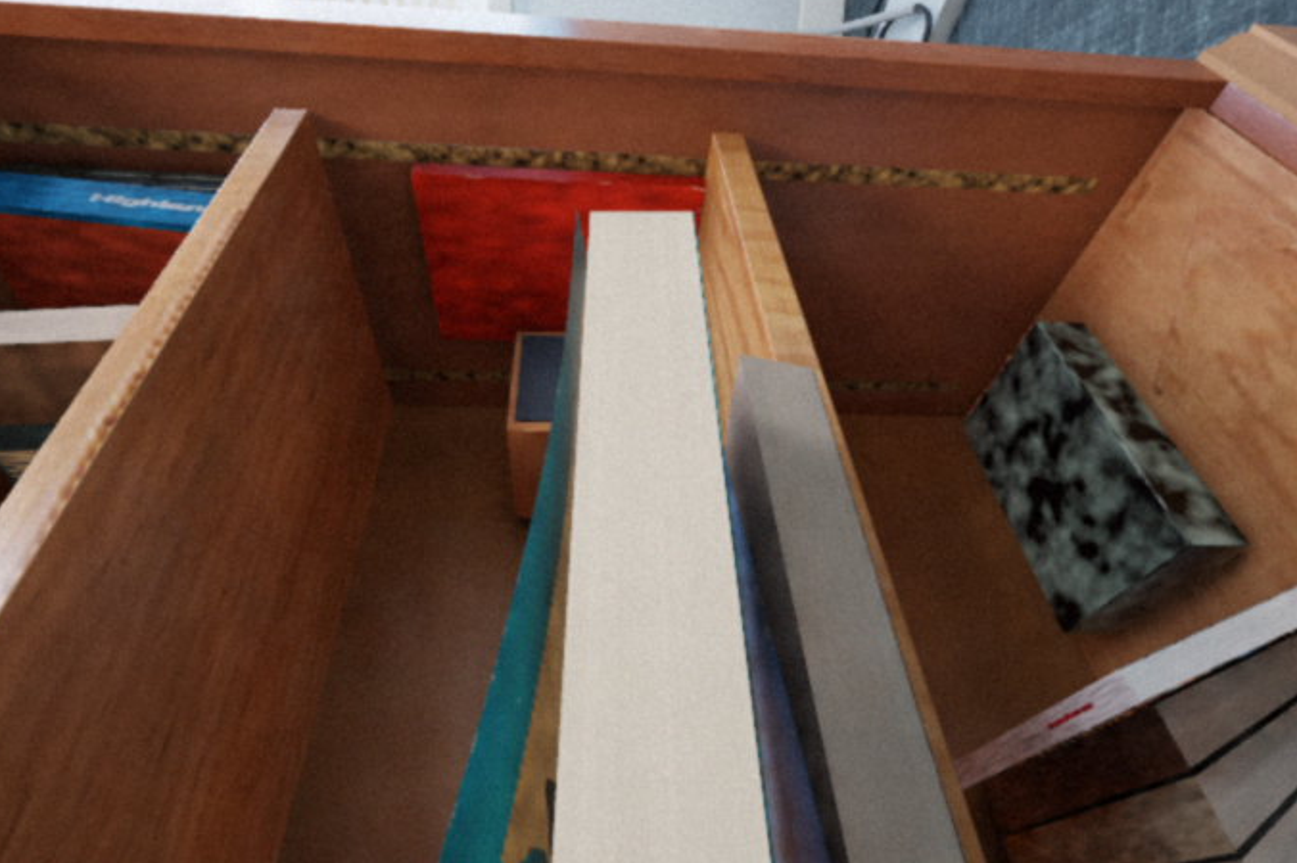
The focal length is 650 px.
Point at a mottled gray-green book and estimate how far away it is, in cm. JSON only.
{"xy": [1100, 491], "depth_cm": 49.3}
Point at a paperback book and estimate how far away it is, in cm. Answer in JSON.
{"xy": [595, 737], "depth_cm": 9.5}
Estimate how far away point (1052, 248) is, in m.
0.569
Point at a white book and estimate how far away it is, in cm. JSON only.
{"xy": [1065, 722], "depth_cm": 32.3}
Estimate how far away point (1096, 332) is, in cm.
55.5
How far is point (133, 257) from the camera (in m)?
0.447
